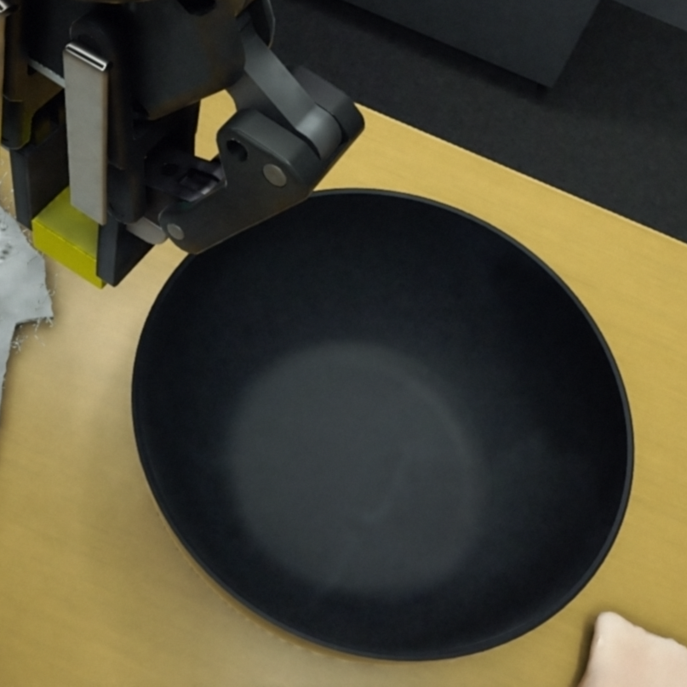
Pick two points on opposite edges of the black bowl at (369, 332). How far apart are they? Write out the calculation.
Actual size ≈ 16.7 cm
Opposite edges: (172, 537), (596, 323)
Size in pixels = √((596 - 172)² + (537 - 323)²) = 475 px
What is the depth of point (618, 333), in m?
0.453
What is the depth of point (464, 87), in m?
1.967
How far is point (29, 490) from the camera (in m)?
0.356
